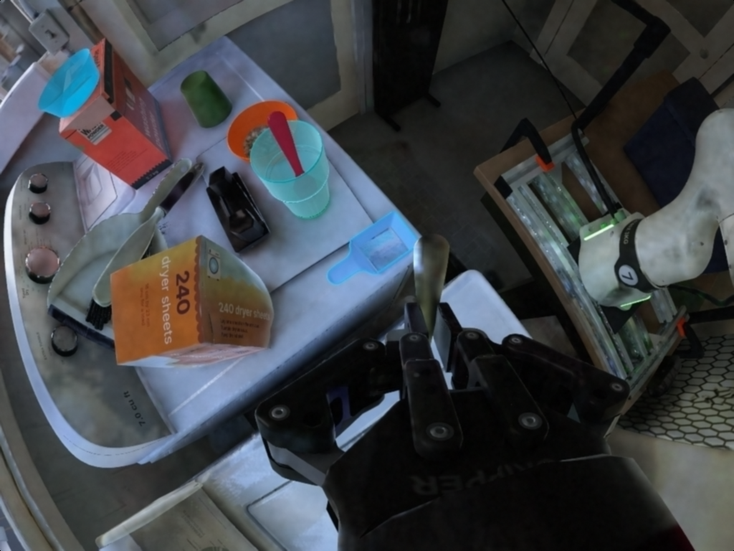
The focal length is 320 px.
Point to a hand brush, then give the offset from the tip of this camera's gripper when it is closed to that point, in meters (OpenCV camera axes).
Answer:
(130,250), offset (-0.381, -0.061, 0.202)

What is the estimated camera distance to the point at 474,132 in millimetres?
1511

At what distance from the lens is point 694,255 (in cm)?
24.9

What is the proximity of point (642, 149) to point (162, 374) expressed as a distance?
1.102 meters

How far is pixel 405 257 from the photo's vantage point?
0.449m

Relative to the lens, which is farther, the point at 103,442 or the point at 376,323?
the point at 376,323

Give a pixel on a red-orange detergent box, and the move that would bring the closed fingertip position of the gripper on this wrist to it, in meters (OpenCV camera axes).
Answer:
(125, 121), offset (-0.411, -0.265, 0.179)

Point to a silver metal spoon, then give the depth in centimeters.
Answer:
(434,259), 15.4 centimeters

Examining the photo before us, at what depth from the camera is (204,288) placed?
0.922ft

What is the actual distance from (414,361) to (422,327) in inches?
1.53

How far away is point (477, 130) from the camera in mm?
1514

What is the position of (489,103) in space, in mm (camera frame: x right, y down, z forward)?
(714, -996, 1552)

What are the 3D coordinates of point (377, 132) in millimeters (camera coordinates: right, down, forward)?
(54, -740, 1521)

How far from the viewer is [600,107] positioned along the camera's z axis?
0.482 metres

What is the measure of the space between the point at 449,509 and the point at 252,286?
1.197 ft

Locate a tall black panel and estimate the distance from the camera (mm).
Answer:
(407, 25), 989 mm

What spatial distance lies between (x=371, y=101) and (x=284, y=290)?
1.391 metres

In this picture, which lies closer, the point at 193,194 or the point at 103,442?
the point at 103,442

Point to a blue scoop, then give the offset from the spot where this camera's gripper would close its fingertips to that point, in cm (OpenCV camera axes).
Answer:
[388, 250], offset (-0.1, -6.0, 27.9)

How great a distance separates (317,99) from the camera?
127.7cm

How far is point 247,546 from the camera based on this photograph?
340 millimetres

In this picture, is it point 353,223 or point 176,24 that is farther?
point 176,24
